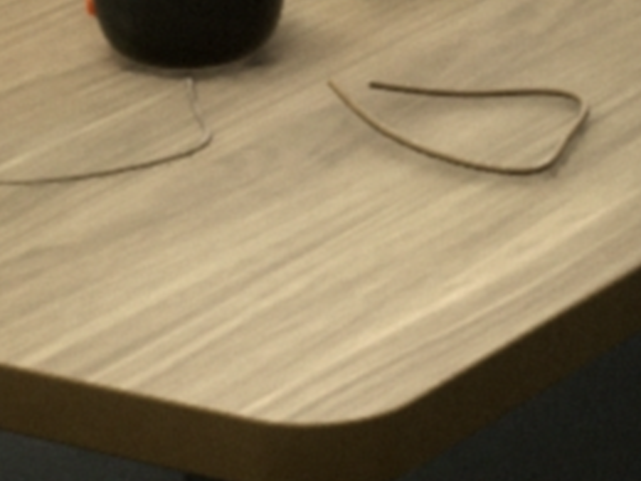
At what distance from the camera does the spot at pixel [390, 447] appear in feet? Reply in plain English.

I'd estimate 6.4 ft.

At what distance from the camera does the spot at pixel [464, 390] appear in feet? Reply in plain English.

I'd estimate 6.5 ft.

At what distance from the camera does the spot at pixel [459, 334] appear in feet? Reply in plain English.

I'd estimate 6.6 ft.

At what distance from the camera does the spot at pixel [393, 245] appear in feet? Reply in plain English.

I'd estimate 6.9 ft.

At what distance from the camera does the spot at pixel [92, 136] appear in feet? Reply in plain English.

I'd estimate 7.4 ft.

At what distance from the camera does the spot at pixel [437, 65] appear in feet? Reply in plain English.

I'd estimate 7.7 ft.

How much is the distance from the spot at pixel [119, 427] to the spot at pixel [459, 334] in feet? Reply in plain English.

Straight line: 0.5 ft.

